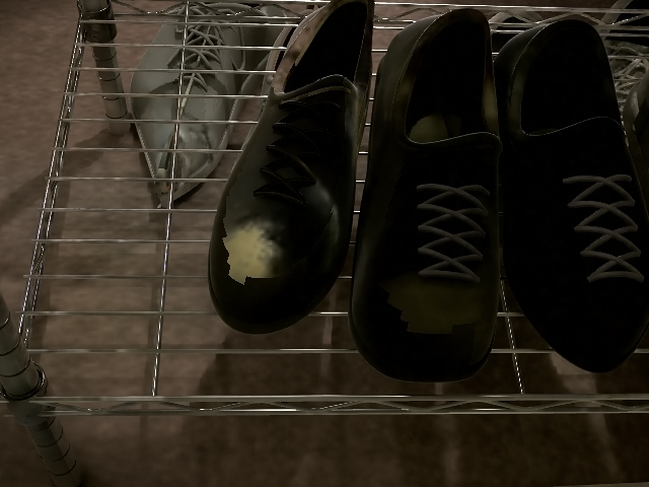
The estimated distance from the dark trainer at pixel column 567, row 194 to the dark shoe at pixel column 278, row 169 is 0.191 meters.
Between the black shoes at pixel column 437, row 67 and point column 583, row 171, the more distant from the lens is the black shoes at pixel column 437, row 67.
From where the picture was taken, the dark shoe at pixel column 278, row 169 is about 0.589 meters away.
